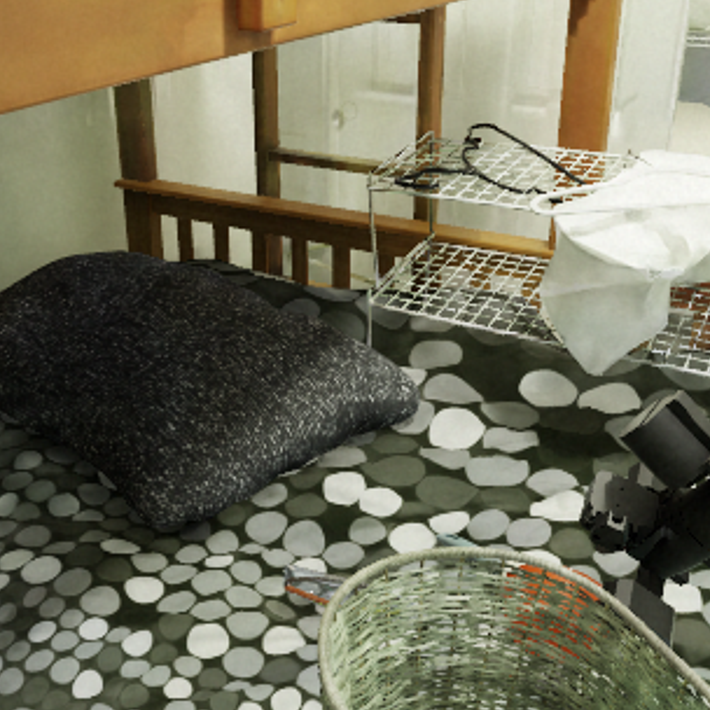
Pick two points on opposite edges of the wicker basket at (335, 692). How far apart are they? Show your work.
True size ≈ 24.2 cm
Edge pixels: (317, 634), (653, 634)
Size in pixels = 653 − 317 = 336 px
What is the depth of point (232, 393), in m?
1.283
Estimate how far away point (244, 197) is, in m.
2.043
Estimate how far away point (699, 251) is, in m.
1.166
